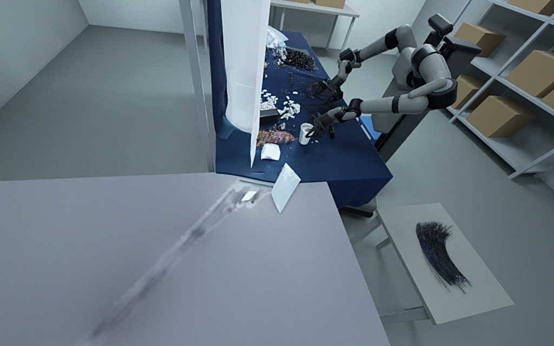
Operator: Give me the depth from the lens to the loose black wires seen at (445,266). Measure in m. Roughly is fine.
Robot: Close to 0.89 m.
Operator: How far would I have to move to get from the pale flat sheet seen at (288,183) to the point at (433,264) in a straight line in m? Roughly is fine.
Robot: ~0.71 m
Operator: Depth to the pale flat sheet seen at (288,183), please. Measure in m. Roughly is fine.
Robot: Estimated at 0.89 m.
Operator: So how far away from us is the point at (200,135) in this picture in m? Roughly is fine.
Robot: It's roughly 2.05 m from the lens.
